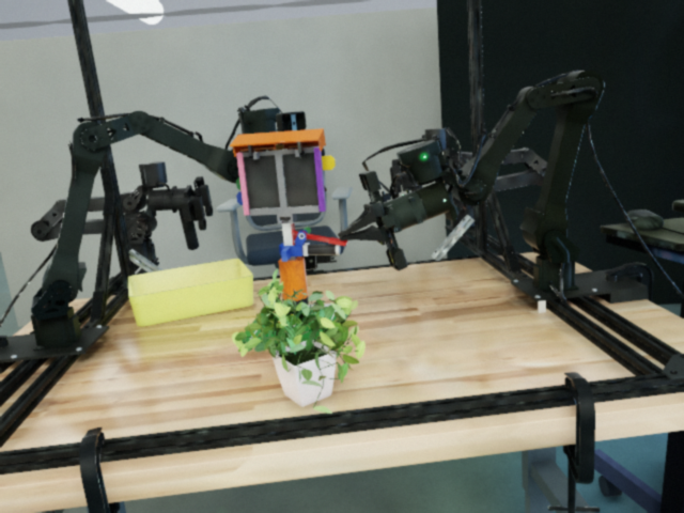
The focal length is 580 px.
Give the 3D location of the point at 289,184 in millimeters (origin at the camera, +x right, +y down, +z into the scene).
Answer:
(-91, -124, 999)

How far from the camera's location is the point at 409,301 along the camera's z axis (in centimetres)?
117.0

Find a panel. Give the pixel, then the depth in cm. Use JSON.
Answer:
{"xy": [264, 175], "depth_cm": 100.2}

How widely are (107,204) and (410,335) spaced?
2.455 ft

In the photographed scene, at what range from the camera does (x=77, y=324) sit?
104.7cm

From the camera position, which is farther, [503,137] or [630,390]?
[503,137]

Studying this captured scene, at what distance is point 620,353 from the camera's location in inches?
32.57

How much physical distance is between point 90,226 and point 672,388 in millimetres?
1410

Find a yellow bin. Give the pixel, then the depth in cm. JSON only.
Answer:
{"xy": [213, 279], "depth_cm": 135.6}

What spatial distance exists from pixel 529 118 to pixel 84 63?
0.923m

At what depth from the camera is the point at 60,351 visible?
1003 millimetres

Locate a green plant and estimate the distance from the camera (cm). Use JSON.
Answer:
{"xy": [309, 369], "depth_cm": 77.6}

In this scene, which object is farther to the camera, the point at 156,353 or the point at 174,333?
the point at 174,333

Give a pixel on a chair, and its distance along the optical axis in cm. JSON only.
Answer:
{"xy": [264, 251], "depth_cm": 294.5}

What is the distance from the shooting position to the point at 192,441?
0.704 metres

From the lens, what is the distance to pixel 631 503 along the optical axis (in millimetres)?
1686

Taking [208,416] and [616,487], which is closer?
[208,416]

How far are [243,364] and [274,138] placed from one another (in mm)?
377

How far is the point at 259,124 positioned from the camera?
1.101 metres

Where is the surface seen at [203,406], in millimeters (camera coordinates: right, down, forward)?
(-194, 210, 817)

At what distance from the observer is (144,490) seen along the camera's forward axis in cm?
68.5

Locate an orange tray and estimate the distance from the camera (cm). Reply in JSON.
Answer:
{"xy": [252, 141], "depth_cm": 97.5}
